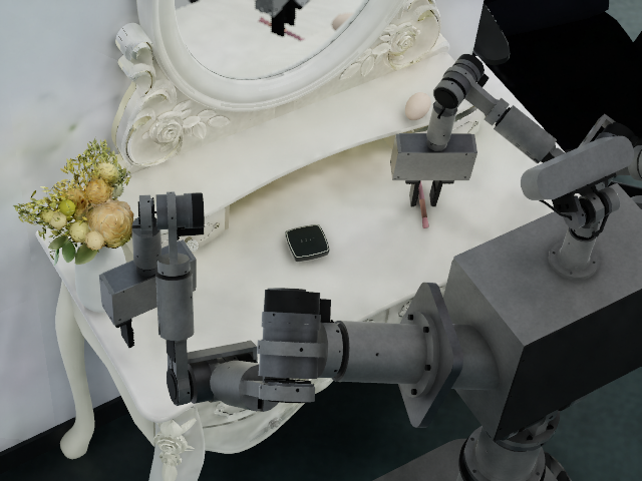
Prompt: How far away does the black makeup compact near [297, 237] sit from the point where this was shot? Tell me briefly.
Response: Estimated at 261 cm.

Prompt: How far from the camera would you say the beige makeup sponge near [415, 102] is? Tell me briefly.
Response: Approximately 269 cm.

Prompt: Has pixel [408, 64] got more than 100 cm of space between it and the camera?
Response: yep

